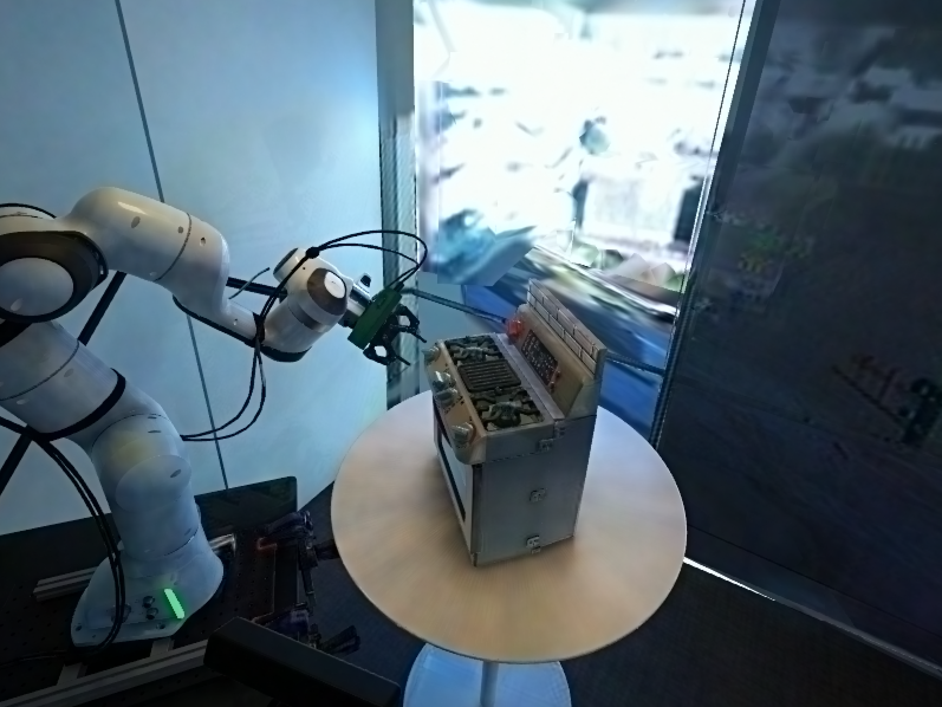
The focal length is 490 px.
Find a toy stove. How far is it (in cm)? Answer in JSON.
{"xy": [515, 473], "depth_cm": 98.9}
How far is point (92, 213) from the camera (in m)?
0.608
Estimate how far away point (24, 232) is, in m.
0.546
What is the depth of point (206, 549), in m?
0.887
